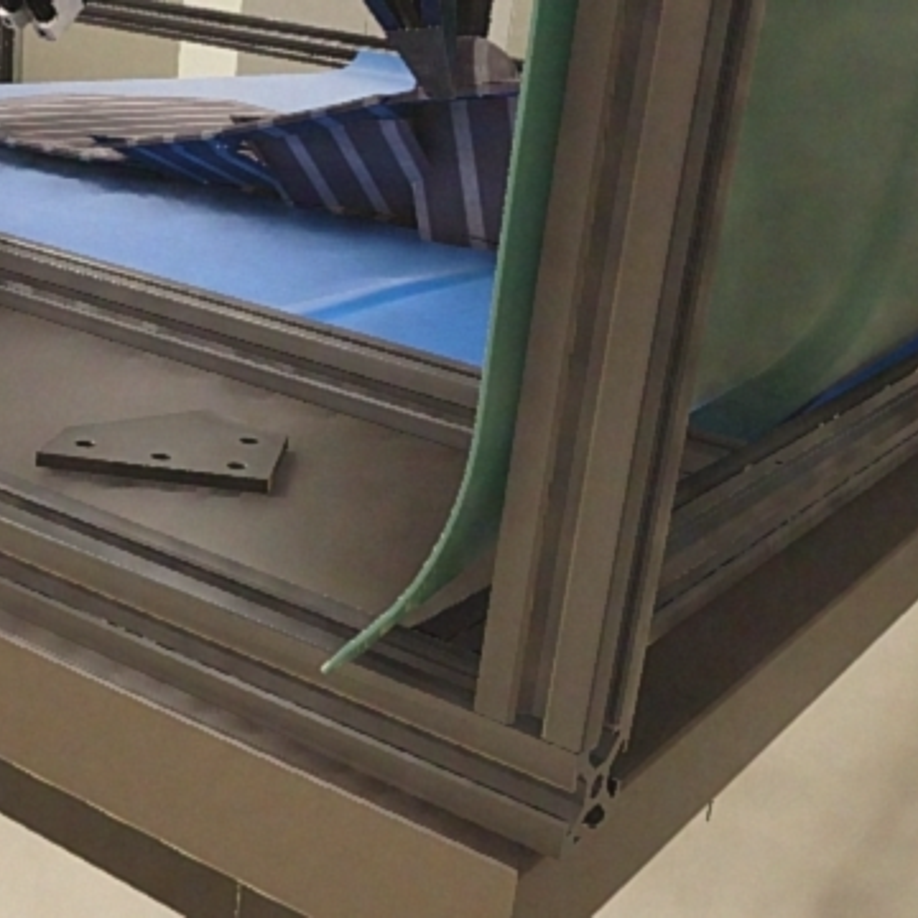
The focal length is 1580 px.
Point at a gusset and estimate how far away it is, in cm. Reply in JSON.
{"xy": [197, 439], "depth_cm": 41.7}
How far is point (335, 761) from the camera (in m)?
0.28
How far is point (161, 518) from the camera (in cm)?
37.6
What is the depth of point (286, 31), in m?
1.67
